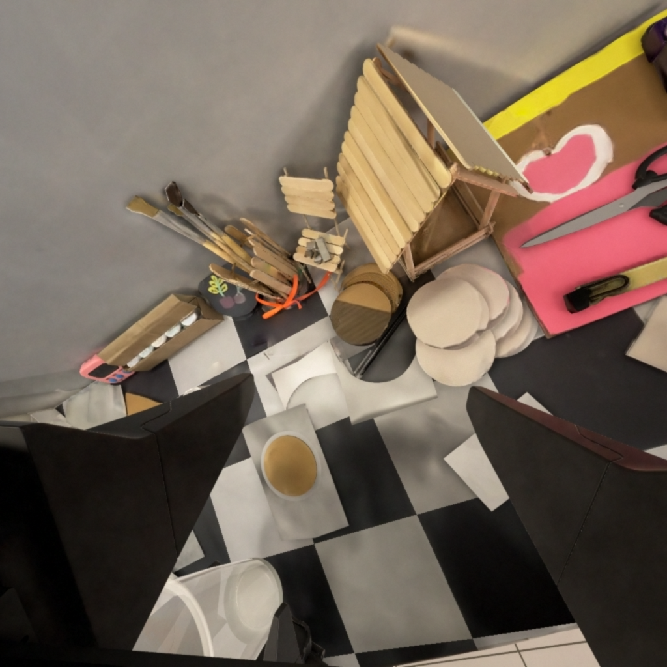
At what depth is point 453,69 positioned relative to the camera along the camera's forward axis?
243mm

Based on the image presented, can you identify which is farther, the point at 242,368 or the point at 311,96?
the point at 242,368

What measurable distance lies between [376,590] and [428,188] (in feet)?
1.401

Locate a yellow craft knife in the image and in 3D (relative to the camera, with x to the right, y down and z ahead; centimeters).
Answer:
[613,288], at (25.6, -4.1, 25.2)

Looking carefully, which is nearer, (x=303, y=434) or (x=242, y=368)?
(x=303, y=434)

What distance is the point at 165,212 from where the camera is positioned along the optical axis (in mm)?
256

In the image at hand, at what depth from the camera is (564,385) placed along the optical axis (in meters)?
0.278

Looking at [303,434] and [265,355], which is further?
[265,355]

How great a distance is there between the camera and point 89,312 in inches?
13.56

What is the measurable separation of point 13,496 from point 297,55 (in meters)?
0.257

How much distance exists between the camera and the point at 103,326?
0.384m

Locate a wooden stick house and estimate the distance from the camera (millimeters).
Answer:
[396, 225], 224 millimeters

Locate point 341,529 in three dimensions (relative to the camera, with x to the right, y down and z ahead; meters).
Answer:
(0.010, 0.245, 0.345)

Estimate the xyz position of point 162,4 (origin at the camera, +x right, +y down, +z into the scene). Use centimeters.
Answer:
(-8.7, -16.8, 14.1)

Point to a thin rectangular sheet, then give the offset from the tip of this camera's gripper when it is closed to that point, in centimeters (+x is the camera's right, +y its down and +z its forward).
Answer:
(304, 520), offset (-4.8, 22.0, 25.0)

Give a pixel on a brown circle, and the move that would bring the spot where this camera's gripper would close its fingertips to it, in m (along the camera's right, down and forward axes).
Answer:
(365, 270), offset (0.028, -0.101, 0.230)

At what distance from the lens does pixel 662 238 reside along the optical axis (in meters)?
0.251

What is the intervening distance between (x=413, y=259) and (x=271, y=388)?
0.835 ft

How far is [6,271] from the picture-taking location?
0.797 ft

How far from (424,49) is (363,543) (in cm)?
49.5

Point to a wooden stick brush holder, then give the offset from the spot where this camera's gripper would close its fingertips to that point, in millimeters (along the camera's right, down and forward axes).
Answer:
(296, 283), offset (-59, -88, 248)

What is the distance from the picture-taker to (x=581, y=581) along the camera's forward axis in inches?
2.42

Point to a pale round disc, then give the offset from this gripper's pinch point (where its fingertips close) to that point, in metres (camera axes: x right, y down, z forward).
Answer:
(491, 293), offset (0.153, -0.065, 0.175)
